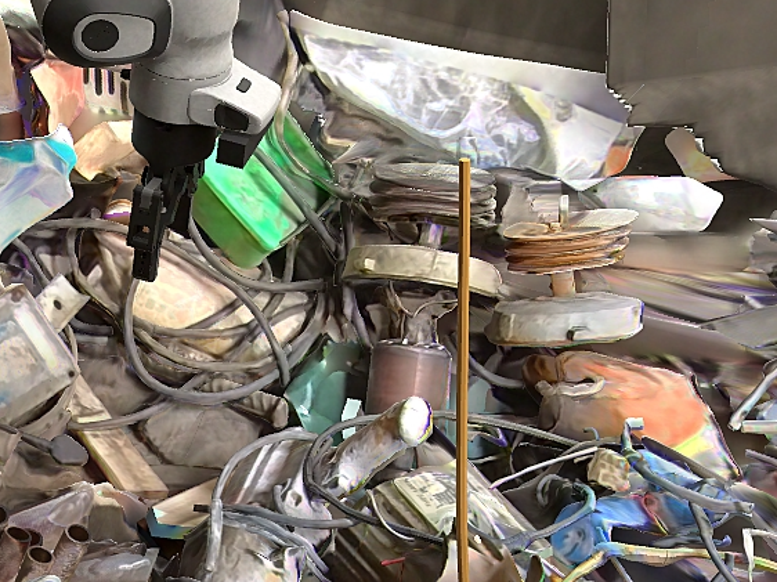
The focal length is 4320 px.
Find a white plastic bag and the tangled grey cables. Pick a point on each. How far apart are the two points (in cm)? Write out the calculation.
White plastic bag: pixel (591, 145), depth ≈ 420.6 cm
Tangled grey cables: pixel (320, 317), depth ≈ 415.1 cm
Difference across the image ≈ 31.3 cm
Depth difference = 420.6 − 415.1 = 5.5 cm
Total distance = √(difference across the image² + depth difference²) = √(31.3² + 5.5²) = 31.8 cm
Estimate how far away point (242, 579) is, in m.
3.823
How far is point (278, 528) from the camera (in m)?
3.832
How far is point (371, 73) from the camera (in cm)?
426.7
